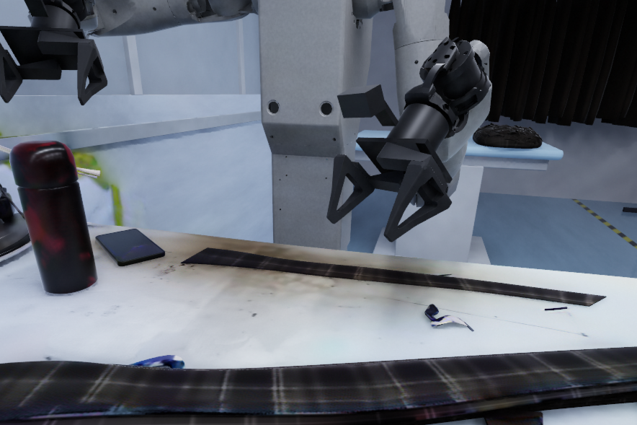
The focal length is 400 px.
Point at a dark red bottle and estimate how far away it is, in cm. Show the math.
Pixel: (61, 220)
Opposite edges: (36, 140), (76, 292)
Size in the image = sqrt((76 - 36)^2 + (292 - 140)^2) = 157 px
Actual size ≈ 20.4 cm
Distance = focal length * actual size / size in the image = 400 * 20.4 / 157 = 52.0 cm
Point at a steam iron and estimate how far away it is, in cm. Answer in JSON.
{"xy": [5, 229], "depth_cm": 67.6}
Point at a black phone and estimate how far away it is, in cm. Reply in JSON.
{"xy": [131, 250], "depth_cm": 68.4}
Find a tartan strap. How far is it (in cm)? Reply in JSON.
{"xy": [249, 422], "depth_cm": 31.1}
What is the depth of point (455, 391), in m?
0.348
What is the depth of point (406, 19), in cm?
80.7
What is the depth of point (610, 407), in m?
0.363
